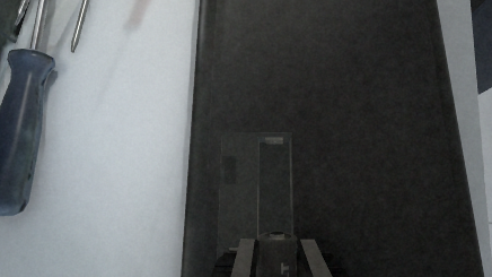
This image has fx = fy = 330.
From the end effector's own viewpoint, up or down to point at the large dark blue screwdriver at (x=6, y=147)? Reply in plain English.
Up, toward the large dark blue screwdriver at (x=6, y=147).
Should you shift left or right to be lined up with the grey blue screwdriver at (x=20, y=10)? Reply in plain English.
The grey blue screwdriver at (x=20, y=10)? left.
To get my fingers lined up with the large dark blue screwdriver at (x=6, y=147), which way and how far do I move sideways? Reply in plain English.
Roughly 13.3 cm left for the large dark blue screwdriver at (x=6, y=147).
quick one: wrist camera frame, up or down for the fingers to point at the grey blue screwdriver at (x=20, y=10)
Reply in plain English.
Shift up.
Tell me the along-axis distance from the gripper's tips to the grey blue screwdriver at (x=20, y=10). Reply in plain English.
About 8.5 cm along the axis.
